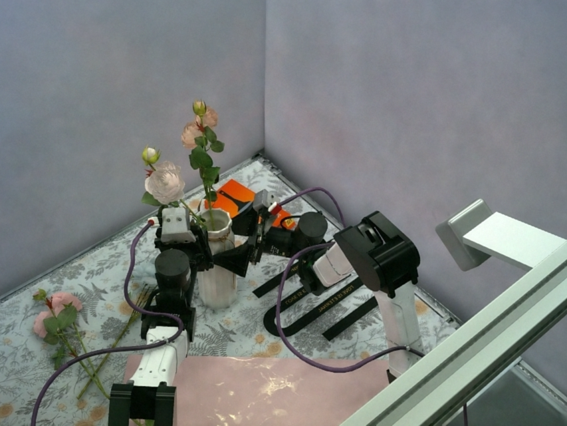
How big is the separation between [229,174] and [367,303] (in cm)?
52.5

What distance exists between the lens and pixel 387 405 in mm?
449

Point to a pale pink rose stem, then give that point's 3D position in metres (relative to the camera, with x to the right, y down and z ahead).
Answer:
(164, 180), at (-0.206, -0.057, 1.395)

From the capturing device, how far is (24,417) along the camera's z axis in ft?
5.07

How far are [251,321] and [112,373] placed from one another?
30.5 centimetres

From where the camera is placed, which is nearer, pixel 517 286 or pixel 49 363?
pixel 517 286

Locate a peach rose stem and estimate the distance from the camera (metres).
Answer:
[206, 115], 1.446 metres

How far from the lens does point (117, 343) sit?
1662 millimetres

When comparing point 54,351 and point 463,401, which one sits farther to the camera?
point 54,351

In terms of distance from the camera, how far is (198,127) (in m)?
1.45

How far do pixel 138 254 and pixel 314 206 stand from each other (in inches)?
17.30

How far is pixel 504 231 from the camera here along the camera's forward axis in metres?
0.59

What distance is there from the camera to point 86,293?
5.731 ft

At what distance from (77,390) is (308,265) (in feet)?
1.69

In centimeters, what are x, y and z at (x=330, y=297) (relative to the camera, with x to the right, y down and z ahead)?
(10.2, 18.5, 175.0)

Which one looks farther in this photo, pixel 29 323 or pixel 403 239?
pixel 29 323

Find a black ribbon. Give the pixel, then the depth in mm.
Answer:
[336,300], 1745 mm

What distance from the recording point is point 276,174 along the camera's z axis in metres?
2.03

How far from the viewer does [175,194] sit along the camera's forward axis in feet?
4.61

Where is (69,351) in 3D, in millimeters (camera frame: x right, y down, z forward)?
(-437, 282, 1648)
